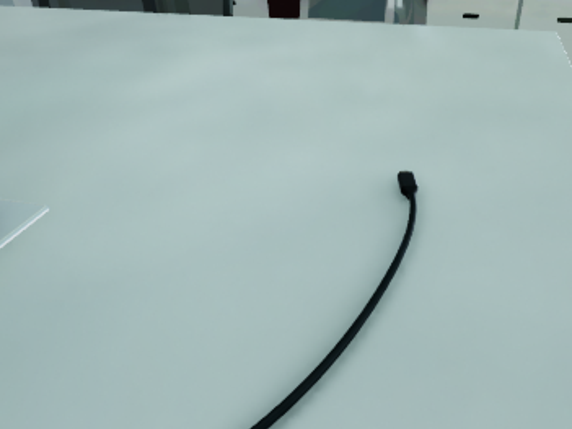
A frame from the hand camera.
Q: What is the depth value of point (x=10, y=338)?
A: About 11.9 inches.
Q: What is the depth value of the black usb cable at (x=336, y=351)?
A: About 10.0 inches.
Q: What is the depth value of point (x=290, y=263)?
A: About 12.5 inches.
